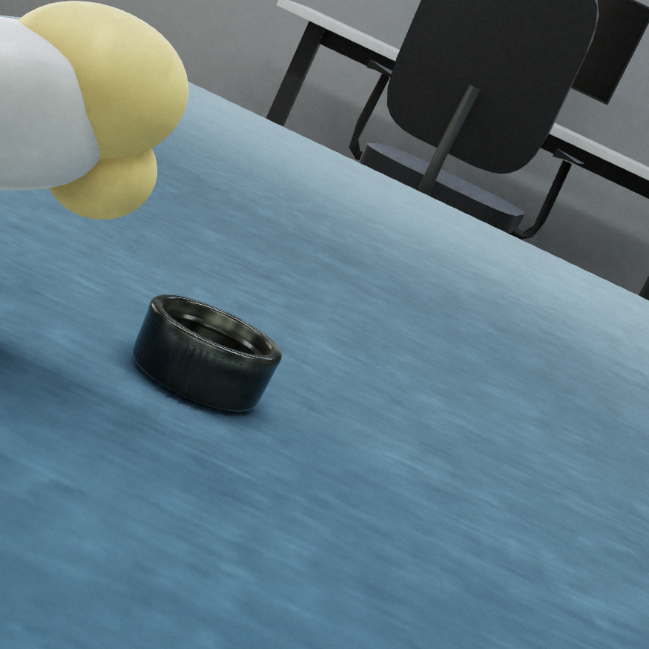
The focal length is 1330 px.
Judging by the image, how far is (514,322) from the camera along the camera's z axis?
49.3 cm

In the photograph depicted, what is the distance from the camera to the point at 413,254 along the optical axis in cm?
53.9

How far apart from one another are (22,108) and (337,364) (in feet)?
0.447

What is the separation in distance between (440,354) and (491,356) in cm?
3.5

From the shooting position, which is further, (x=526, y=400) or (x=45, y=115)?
(x=526, y=400)

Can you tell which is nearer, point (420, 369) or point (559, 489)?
point (559, 489)

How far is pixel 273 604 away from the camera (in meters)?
0.184

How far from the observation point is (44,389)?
22.2 cm

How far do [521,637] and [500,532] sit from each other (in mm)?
46

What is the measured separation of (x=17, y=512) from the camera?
0.176m

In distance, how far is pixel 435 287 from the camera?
1.603ft

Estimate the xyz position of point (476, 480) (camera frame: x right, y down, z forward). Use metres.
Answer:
(0.032, 0.033, 0.283)

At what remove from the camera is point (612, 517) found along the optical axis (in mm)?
303

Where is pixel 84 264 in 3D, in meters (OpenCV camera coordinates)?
(-0.055, -0.014, 0.306)

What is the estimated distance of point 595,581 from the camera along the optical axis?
0.836ft

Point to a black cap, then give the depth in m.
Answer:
[176, 352], 0.246 m

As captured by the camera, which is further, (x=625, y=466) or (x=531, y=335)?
(x=531, y=335)

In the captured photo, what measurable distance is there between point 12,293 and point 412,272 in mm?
252
